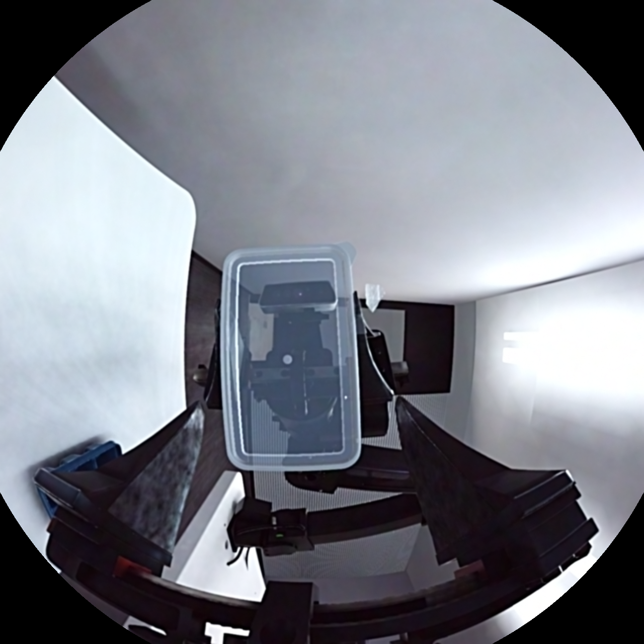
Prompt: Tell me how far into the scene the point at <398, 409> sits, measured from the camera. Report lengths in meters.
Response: 0.102 m

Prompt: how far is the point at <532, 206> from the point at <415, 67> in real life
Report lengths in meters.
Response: 0.713 m

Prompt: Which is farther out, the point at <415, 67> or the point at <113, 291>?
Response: the point at <415, 67>

